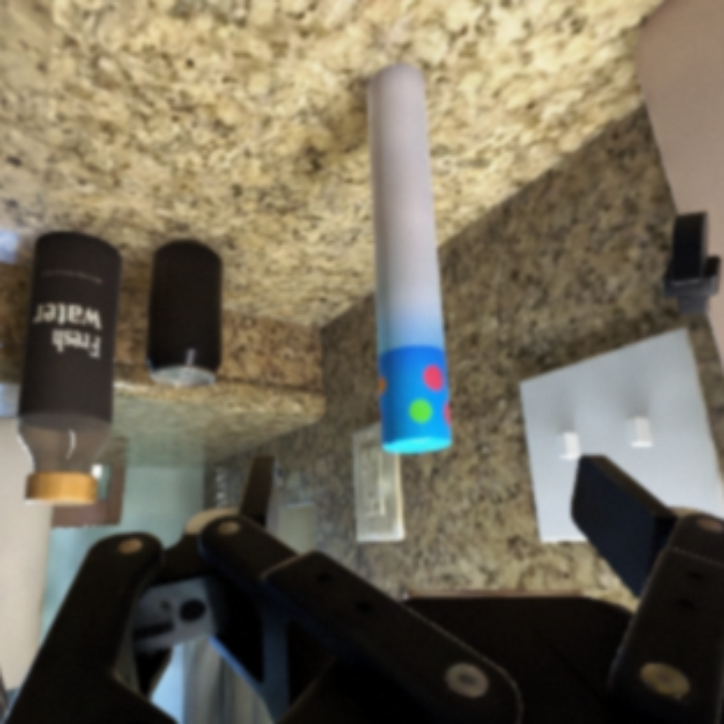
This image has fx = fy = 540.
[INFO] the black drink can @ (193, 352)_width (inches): 2.4
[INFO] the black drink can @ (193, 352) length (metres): 0.130
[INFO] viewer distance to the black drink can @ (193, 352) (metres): 0.443
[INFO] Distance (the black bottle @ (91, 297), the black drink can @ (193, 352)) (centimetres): 9.8
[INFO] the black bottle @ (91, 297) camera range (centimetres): 44.8
